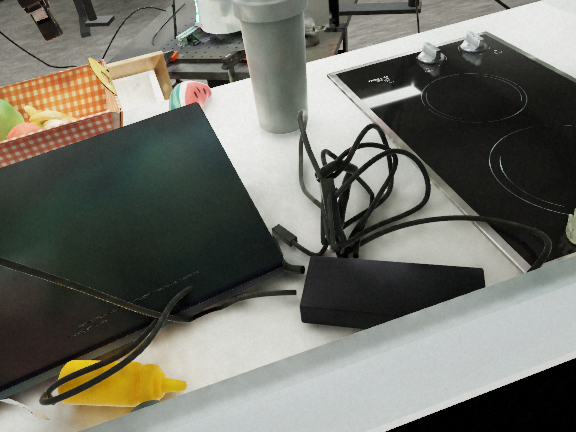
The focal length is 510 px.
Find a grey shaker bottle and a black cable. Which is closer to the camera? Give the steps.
Grey shaker bottle: pixel (278, 87), depth ≈ 67.8 cm
Black cable: pixel (330, 223), depth ≈ 50.8 cm
Depths: 50.8 < 67.8
Answer: black cable
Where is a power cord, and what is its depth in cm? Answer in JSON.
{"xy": [350, 155], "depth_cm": 54.7}
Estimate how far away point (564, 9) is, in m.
0.925
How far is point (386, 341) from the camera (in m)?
0.340
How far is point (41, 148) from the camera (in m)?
0.644
